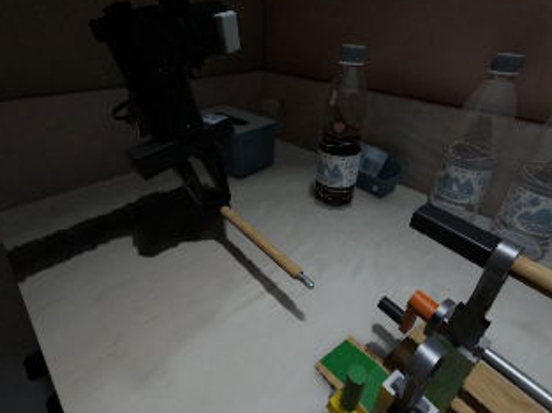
- the bottle at [346, 122] how wide
- Around 56 mm across.
- What is the maximum extent of the bottle at [346, 122]?
- I'd put the bottle at [346, 122] at 208 mm.
- Which one is closer to the lens, the rod at [272, 253] or the post at [415, 378], in this image?
- The post is closer.
